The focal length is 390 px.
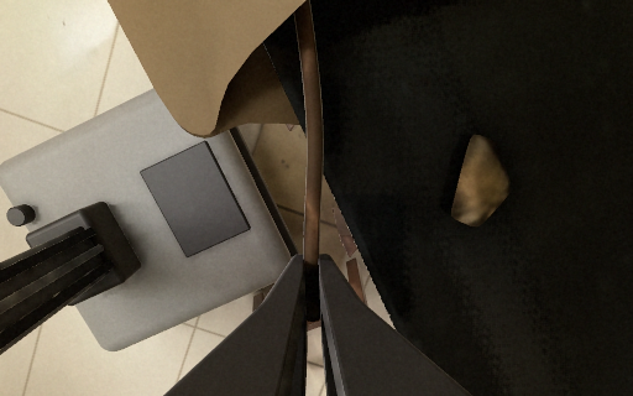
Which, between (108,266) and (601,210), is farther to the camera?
(108,266)

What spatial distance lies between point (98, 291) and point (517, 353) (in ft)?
2.587

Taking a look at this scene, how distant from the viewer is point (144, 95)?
0.768 m

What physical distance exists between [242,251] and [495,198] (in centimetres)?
74.4

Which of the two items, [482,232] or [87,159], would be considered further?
[87,159]

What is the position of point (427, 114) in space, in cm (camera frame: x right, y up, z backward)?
(3.2, 2.4, -11.2)

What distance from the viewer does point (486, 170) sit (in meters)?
0.109

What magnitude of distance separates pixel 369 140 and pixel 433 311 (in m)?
0.057

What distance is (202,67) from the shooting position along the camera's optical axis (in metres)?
0.101

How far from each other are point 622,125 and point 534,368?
0.261ft

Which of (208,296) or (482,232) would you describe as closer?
(482,232)

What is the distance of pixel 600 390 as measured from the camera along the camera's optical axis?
13.0 centimetres

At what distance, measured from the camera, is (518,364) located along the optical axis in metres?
0.128

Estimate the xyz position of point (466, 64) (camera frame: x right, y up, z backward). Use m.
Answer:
(0.042, 0.037, -0.110)

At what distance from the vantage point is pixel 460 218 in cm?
11.3

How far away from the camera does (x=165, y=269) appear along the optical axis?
0.823 metres

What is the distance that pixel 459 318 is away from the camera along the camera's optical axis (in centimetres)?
12.4
